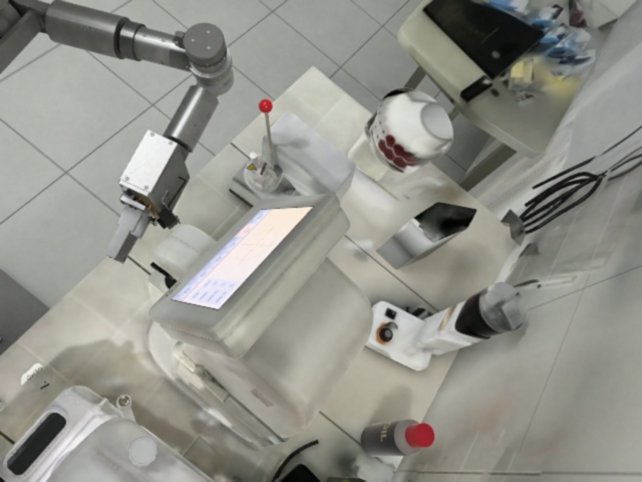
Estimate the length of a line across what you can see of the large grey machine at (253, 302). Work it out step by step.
True size ≈ 26.5 cm
Edges: (233, 225), (288, 438)
Apparent size = √((288 - 233)² + (438 - 225)²) = 220 px
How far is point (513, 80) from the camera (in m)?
1.499
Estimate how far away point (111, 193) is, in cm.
183.1
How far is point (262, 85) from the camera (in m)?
2.229
